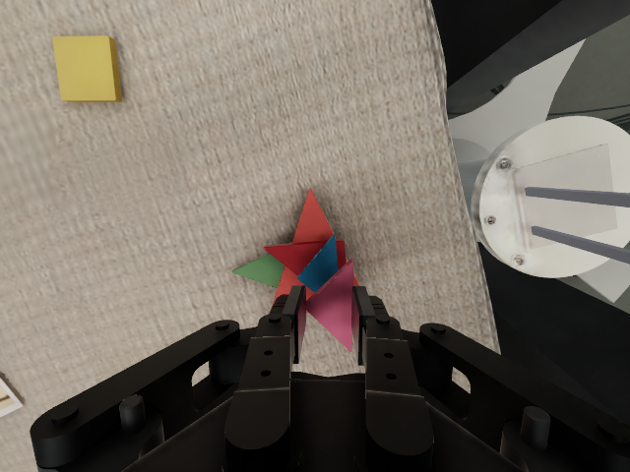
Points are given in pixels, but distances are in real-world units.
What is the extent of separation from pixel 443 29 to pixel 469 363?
0.51 meters

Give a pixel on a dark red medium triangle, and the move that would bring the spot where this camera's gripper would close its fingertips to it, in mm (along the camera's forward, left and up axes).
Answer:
(298,254), offset (36, 17, 25)

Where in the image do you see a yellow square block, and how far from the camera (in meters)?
[98,83], 0.186 meters

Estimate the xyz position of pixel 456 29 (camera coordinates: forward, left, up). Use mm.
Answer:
(404, -188, 276)

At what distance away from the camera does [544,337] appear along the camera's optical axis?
0.40 meters

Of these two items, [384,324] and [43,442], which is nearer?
[43,442]

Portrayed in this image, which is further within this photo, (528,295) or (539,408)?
(528,295)

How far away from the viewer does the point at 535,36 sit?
31.4cm

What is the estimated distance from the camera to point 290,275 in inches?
7.77

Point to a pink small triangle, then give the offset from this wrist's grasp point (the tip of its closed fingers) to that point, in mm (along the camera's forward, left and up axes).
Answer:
(331, 294), offset (2, -1, 7)

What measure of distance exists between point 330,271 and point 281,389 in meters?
0.12

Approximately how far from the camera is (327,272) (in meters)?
0.18

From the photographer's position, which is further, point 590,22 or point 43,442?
point 590,22

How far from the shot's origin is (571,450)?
65 mm

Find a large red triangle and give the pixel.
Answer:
(318,230)

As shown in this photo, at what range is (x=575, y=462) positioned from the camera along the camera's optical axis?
65mm

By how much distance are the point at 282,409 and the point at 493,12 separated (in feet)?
1.38

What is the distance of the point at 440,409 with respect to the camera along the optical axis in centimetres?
10.0

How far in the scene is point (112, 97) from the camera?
0.19 metres

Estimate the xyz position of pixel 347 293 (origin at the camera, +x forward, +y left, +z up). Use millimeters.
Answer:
(154, -17, -29)

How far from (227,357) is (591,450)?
97 millimetres
